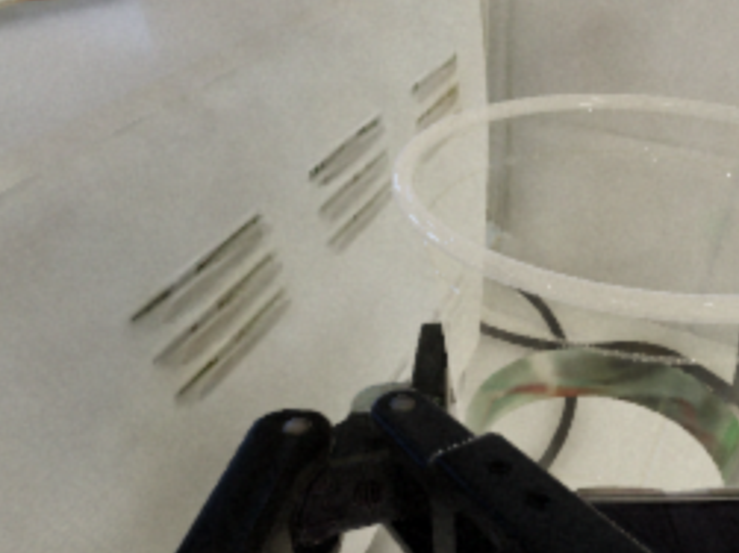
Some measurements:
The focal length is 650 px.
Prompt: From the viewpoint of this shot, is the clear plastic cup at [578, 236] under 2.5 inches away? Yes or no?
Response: No.

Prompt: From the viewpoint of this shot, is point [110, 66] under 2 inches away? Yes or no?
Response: No.

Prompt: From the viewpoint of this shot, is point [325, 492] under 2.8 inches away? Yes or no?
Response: No.

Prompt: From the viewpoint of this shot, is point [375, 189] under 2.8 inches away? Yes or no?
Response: No.

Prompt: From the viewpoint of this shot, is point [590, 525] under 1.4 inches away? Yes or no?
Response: No.

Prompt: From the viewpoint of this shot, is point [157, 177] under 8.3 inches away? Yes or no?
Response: Yes.

